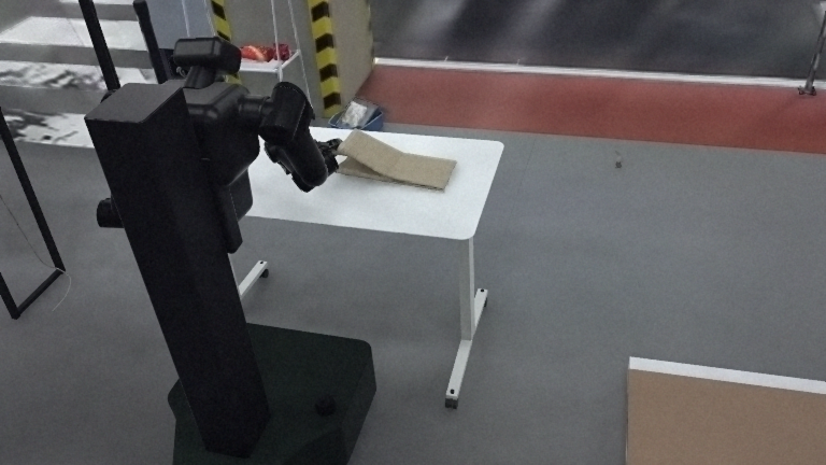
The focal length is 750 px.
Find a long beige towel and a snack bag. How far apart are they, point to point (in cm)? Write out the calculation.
Long beige towel: at (376, 154), depth ≈ 258.8 cm
Snack bag: at (252, 52), depth ≈ 428.0 cm
Gap in the image plane ≈ 110.0 cm
Depth gap = 428.0 - 258.8 = 169.2 cm
Straight-line distance = sqrt(gap in the image plane^2 + depth gap^2) = sqrt(110.0^2 + 169.2^2) = 201.8 cm
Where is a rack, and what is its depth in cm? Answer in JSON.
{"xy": [250, 65], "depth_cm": 425.7}
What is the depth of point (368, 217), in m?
2.388
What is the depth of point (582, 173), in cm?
397.6
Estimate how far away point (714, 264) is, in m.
3.307
